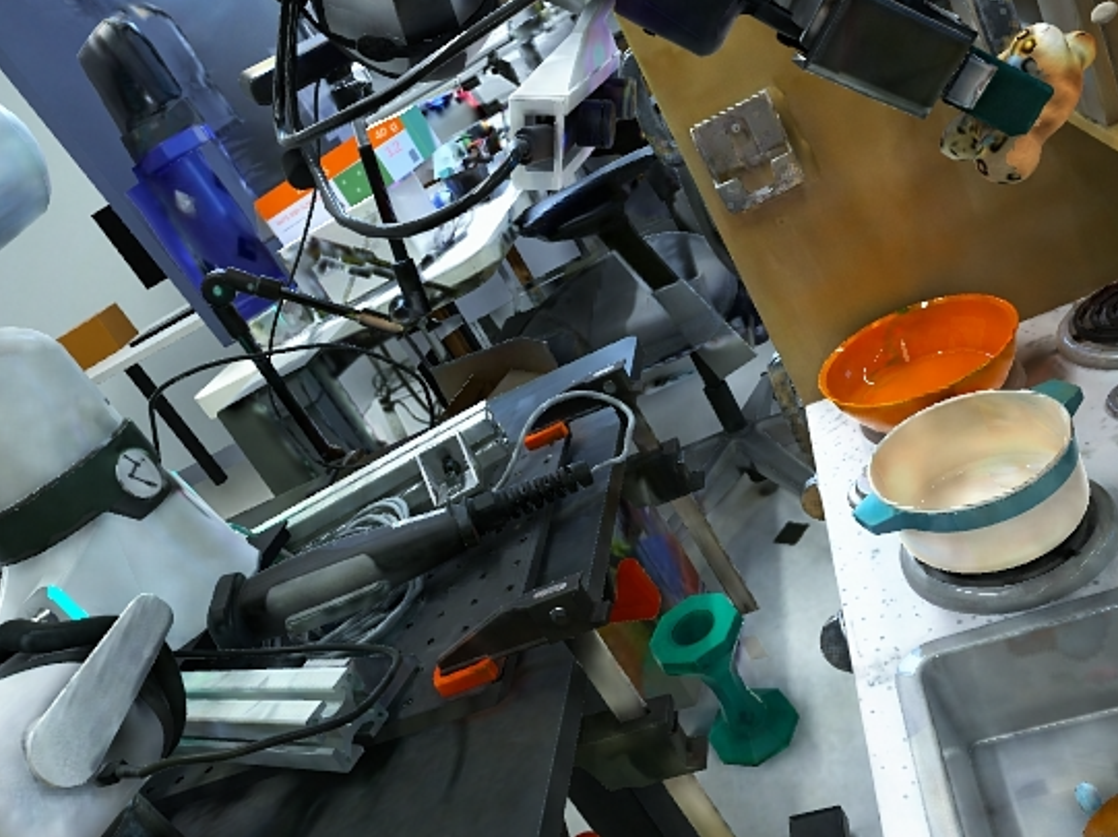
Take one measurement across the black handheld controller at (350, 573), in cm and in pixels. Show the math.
Real size ≈ 22.4 cm
Opposite edges: (206, 623), (543, 508)
Size in pixels = √((543 - 206)² + (623 - 508)²) = 356 px
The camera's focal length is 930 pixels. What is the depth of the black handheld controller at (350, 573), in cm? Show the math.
Depth = focal length × real size / size in pixels = 930 × 22.4 / 356 = 58.5 cm
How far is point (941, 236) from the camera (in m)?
0.799
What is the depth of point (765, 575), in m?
1.660
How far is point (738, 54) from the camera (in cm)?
75.2
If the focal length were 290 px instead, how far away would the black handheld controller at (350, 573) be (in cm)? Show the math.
Depth = focal length × real size / size in pixels = 290 × 22.4 / 356 = 18.2 cm
